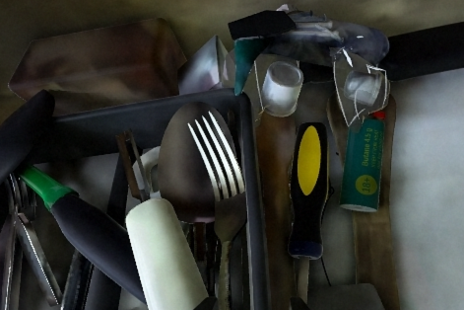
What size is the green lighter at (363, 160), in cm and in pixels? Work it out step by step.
Physical span ≈ 7.2 cm
Edge pixels: (358, 211), (368, 113)
Span in the image = √((368 - 358)² + (211 - 113)²) = 99 px
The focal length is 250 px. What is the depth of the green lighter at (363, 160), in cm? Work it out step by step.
Depth = focal length · physical span / span in the image = 250 · 7.2 / 99 = 18.2 cm
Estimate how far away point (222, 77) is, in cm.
18.8
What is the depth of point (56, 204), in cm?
16.4
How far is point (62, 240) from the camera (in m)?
0.189
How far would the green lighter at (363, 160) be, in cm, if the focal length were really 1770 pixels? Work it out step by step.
Depth = focal length · physical span / span in the image = 1770 · 7.2 / 99 = 128.7 cm
